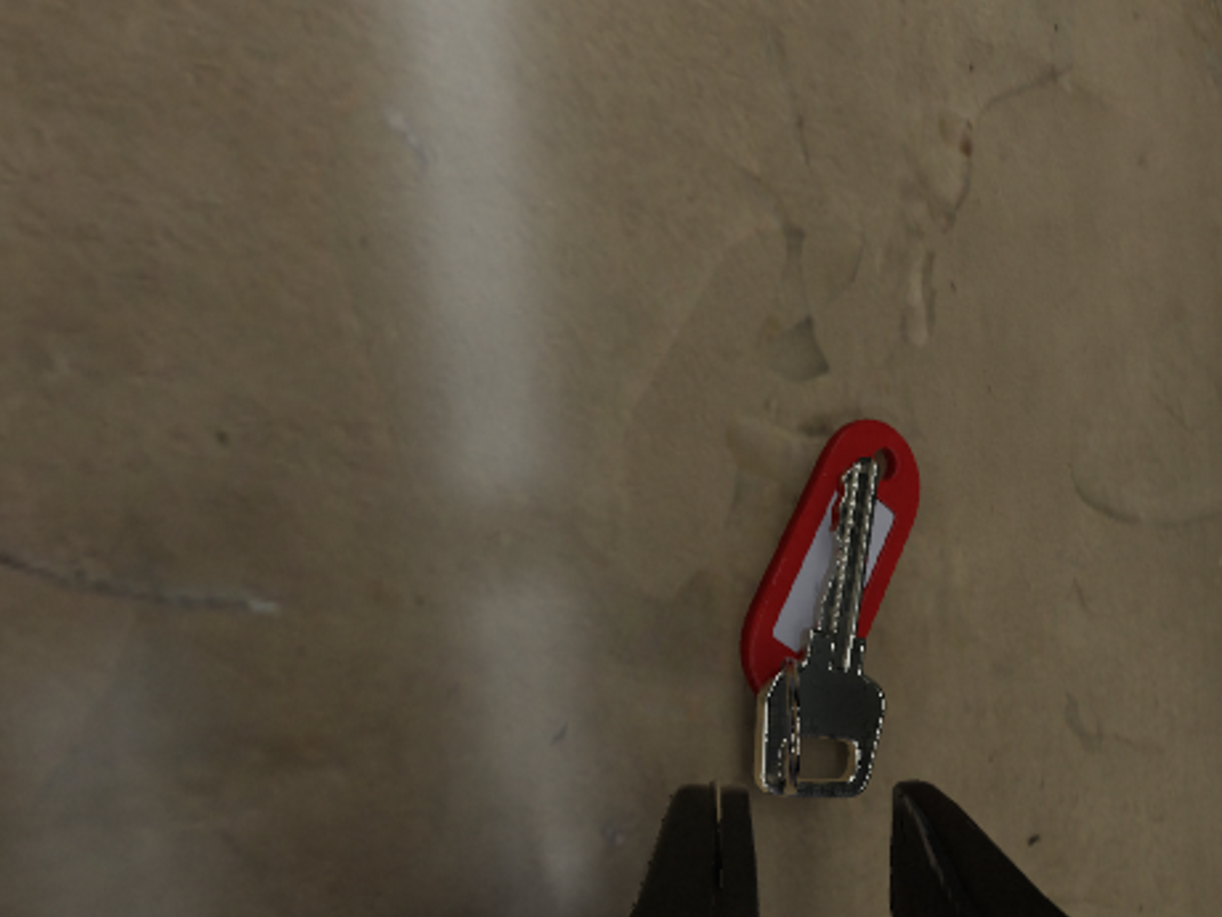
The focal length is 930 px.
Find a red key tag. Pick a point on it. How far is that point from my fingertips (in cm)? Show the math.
Where the fingertips would meet: at (812, 904), depth ~ 9.9 cm
Red key tag: at (851, 554), depth ~ 14.3 cm
Forward = object depth - fingertip depth = 14.3 - 9.9 = 4.4 cm
Right of the fingertips ~ 1.2 cm
Down from the fingertips ~ -3.5 cm
Total distance = sqrt(forward**2 + right**2 + down**2) = sqrt(4.4**2 + 1.2**2 + (-3.5)**2) = 5.7 cm
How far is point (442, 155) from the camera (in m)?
0.11
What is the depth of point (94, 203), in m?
0.09
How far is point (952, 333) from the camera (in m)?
0.16
